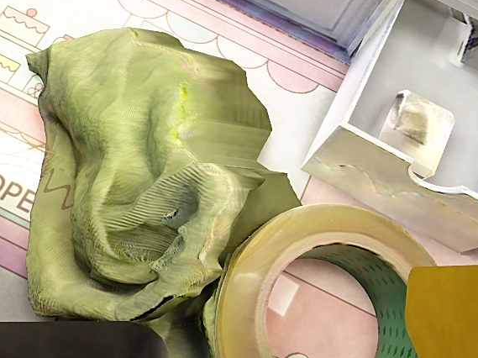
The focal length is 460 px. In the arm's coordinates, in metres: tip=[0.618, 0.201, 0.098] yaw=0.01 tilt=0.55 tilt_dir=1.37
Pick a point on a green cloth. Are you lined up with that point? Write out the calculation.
Green cloth: at (126, 126)
Where the gripper would land: (162, 315)
Gap right in the picture ≈ -0.020 m
Gap up in the picture ≈ 0.089 m
Picture right, in the arm's axes = (cos(yaw), sin(yaw)) = (cos(0.01), sin(0.01)) = (1.000, 0.010)
Picture up, in the arm's axes = (-sin(yaw), cos(yaw)) = (-0.010, 1.000)
Move = gap right · picture right + gap up · picture up = -0.020 · (1.000, 0.010) + 0.089 · (-0.010, 1.000) = (-0.021, 0.089) m
Target = tip + move = (0.618, 0.201) + (-0.021, 0.089) = (0.597, 0.290) m
Length of the move = √((-0.021)² + 0.089²) = 0.091 m
Lined up (within 0.02 m)? 0.091 ≥ 0.02, so no
